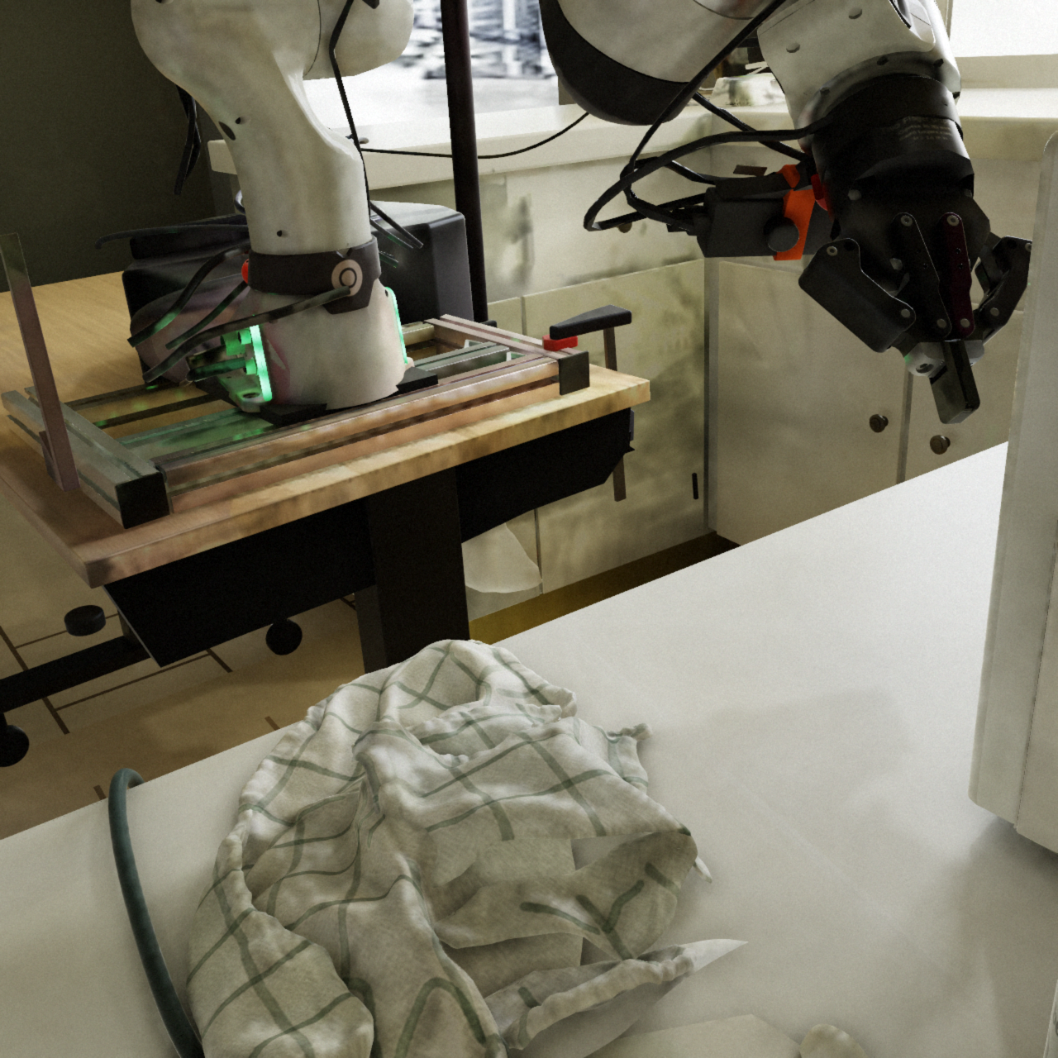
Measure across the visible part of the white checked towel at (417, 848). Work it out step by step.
Real span ~ 21.3 cm
Endpoints: (218, 848), (696, 848)
Span in the image = 696 - 218 = 478 px
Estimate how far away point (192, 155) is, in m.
0.97
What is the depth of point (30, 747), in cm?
196.2
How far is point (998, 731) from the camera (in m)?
0.47
